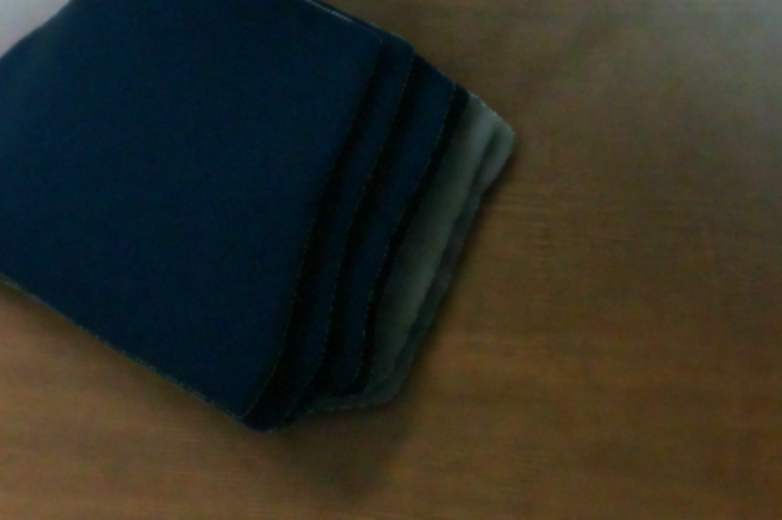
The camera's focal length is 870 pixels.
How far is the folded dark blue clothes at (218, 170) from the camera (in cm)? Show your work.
True size: about 28.7 cm
Opposite edges: (9, 48), (391, 271)
Size in pixels = sqrt((391 - 9)^2 + (271 - 48)^2) = 442 px
Distance = focal length * true size / size in pixels = 870 * 28.7 / 442 = 56.5 cm
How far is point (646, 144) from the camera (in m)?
0.596
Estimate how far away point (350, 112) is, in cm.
53.4
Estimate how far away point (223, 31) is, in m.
0.547
